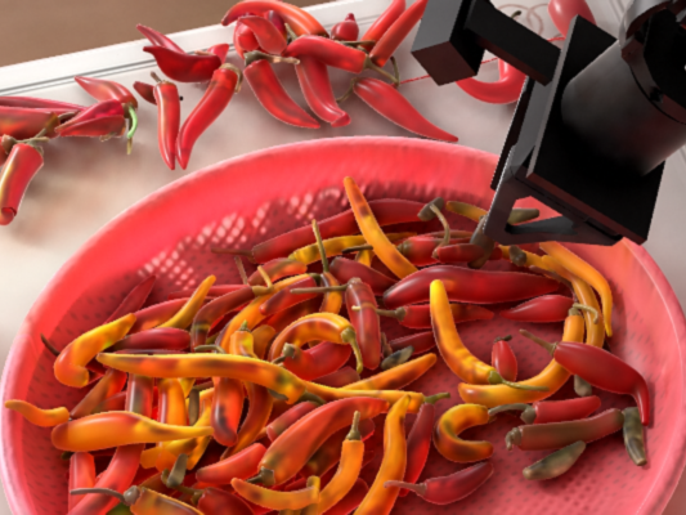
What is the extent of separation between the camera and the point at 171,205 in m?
1.18

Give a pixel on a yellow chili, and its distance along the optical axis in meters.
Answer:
(454,359), 1.114 meters

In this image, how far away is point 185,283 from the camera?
1184 millimetres

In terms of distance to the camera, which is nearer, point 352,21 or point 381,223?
point 381,223

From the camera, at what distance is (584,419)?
107.8 cm

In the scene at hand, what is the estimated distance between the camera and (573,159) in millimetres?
965

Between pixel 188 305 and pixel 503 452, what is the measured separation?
0.20 meters

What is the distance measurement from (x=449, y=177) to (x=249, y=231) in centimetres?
12.0

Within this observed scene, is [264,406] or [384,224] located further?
[384,224]

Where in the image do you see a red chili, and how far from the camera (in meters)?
(225, 394), 1.080 meters

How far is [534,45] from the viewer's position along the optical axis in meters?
0.96

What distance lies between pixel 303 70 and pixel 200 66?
63 millimetres

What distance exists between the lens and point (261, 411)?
3.546 ft

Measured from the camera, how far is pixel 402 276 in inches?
45.70

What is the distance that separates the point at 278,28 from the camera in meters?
1.31

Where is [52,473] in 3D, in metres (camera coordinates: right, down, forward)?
(-0.152, 0.113, 1.088)

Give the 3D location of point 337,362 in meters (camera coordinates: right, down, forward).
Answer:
(-0.003, 0.056, 1.116)

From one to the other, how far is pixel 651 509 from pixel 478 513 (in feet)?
0.33

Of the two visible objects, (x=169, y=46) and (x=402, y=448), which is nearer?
(x=402, y=448)
